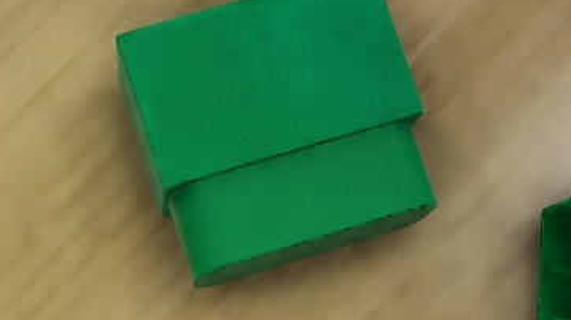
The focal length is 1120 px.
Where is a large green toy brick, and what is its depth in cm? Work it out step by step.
Location: (253, 83)
Edges: (146, 166), (414, 84)
Apparent size = sqrt((414 - 146)^2 + (166 - 84)^2) = 280 px
Real size ≈ 6.4 cm
Distance from the camera = focal length * real size / apparent size = 1120 * 6.4 / 280 = 25.6 cm
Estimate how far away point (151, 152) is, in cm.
25.4
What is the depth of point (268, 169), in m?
0.255
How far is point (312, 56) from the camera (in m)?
0.258
